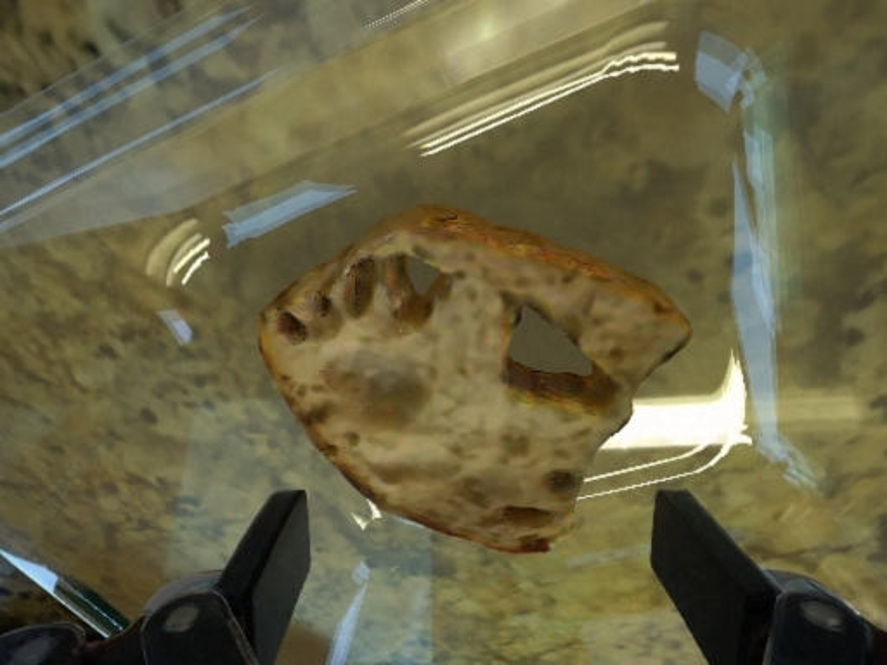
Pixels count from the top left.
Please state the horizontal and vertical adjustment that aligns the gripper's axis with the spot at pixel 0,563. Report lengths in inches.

Left 7.3 in, down 2.3 in

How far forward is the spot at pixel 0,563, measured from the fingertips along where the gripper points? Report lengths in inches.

Approximately 2.2 in

